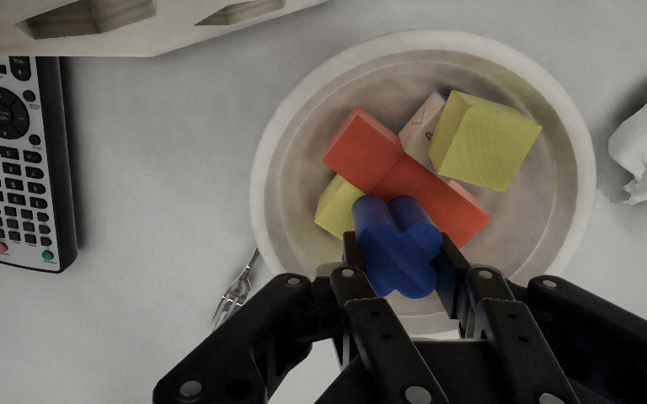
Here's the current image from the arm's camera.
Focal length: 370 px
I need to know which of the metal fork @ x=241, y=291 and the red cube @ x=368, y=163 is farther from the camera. the metal fork
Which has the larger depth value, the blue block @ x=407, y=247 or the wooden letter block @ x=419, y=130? the wooden letter block
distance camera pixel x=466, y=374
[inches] 3.4 in
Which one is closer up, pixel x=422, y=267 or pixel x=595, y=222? pixel x=422, y=267
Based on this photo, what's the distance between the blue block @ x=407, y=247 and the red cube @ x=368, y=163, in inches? 2.0 in
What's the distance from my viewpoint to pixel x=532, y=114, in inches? 6.3 in
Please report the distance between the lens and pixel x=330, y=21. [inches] 7.8 in
